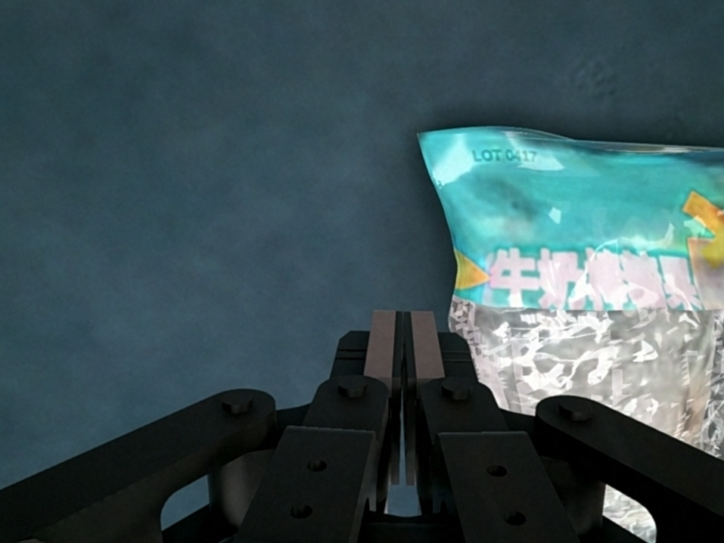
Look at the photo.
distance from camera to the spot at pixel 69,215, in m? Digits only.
0.281

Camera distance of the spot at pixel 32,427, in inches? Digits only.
12.3

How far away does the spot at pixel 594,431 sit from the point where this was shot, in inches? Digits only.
4.0

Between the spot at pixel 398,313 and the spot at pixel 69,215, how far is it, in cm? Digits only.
18.3

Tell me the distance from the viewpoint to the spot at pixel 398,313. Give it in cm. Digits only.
15.2

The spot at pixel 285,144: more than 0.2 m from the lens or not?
Yes

